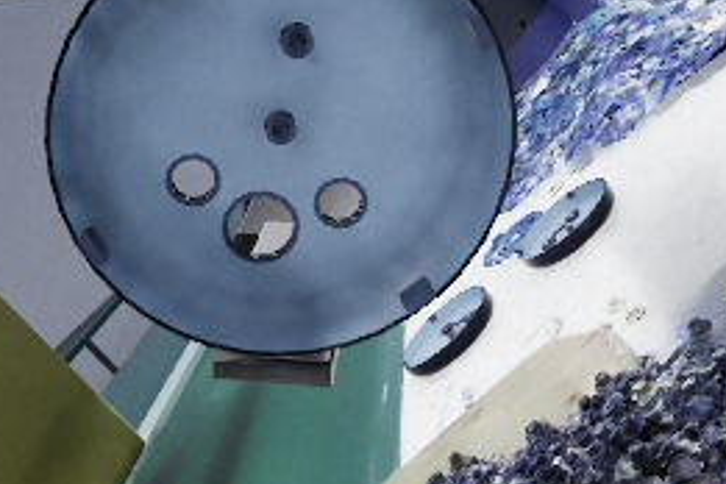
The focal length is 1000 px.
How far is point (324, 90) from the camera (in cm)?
14.6
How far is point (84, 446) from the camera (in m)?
0.83
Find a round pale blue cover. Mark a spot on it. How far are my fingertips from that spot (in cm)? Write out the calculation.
Where the fingertips would meet: at (294, 190), depth ≈ 9.0 cm
Round pale blue cover: at (429, 343), depth ≈ 59.9 cm
Ahead = object depth - fingertip depth = 59.9 - 9.0 = 50.9 cm
Right of the fingertips ≈ 9.4 cm
Down from the fingertips ≈ 12.5 cm
Straight-line distance = √(ahead² + right² + down²) = √(50.9² + 9.4² + 12.5²) = 53.2 cm
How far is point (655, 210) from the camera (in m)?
0.50
